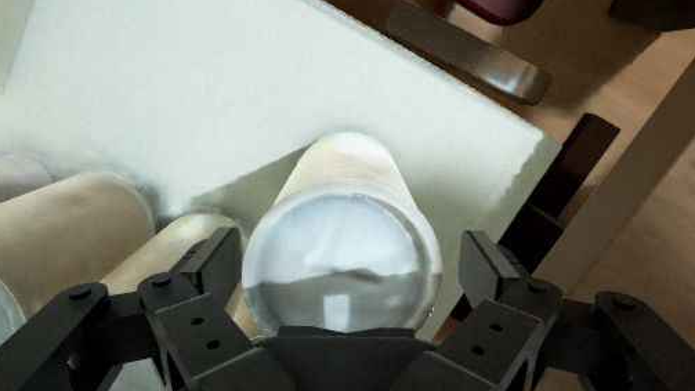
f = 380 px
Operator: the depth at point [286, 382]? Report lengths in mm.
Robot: About 60mm.
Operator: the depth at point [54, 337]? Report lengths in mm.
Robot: About 81mm.
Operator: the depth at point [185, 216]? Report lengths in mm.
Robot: About 237mm.
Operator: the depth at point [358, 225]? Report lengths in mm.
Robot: About 126mm.
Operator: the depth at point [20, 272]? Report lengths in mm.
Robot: About 146mm.
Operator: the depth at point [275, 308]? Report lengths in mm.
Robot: About 136mm.
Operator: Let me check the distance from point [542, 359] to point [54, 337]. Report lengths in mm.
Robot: About 116mm apart.
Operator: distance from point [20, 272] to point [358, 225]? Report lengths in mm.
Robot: I get 133mm.
